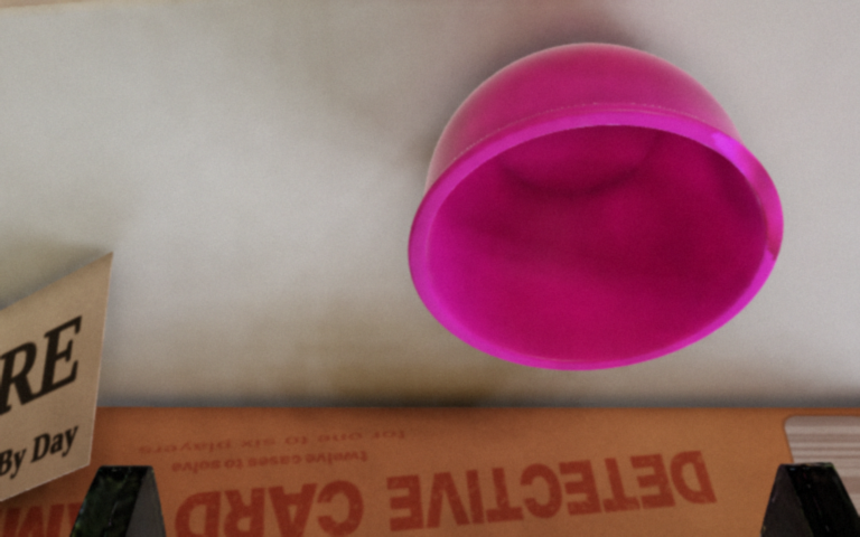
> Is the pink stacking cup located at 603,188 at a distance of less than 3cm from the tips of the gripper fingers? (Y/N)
N
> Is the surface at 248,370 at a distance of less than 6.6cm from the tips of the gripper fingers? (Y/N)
N
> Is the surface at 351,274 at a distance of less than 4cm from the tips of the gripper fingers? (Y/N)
N
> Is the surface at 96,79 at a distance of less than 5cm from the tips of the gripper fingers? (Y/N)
N
